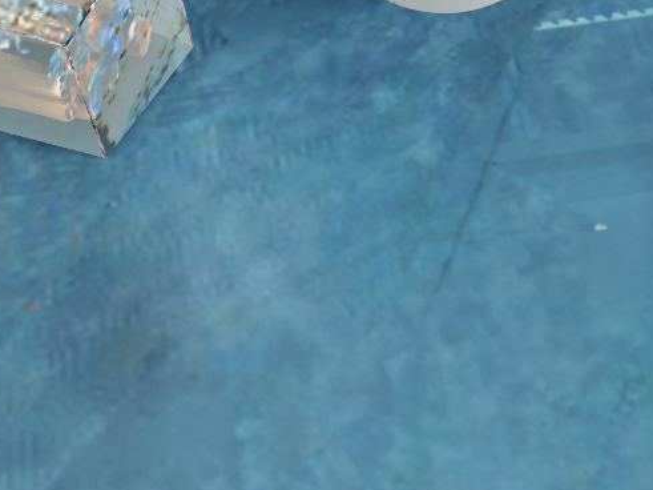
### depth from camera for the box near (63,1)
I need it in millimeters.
363 millimeters

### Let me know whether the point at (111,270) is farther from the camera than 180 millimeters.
yes

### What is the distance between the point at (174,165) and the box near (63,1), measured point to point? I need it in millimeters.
87 millimeters

